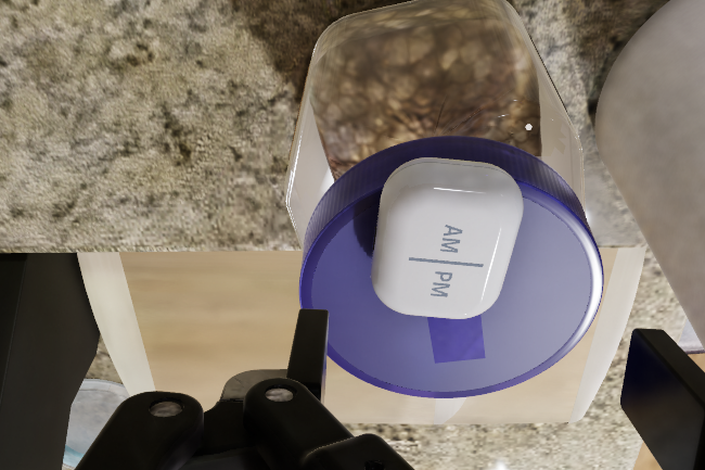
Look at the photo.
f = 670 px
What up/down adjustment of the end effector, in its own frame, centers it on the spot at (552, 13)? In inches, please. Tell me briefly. Move the gripper 3 inches up.
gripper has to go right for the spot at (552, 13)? yes
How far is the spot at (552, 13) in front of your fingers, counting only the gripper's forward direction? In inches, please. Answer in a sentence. The spot at (552, 13) lies ahead of the gripper tips, along the gripper axis, by 9 inches.
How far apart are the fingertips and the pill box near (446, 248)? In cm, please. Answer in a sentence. Measured at the fingertips, my distance to the pill box near (446, 248) is 4 centimeters.
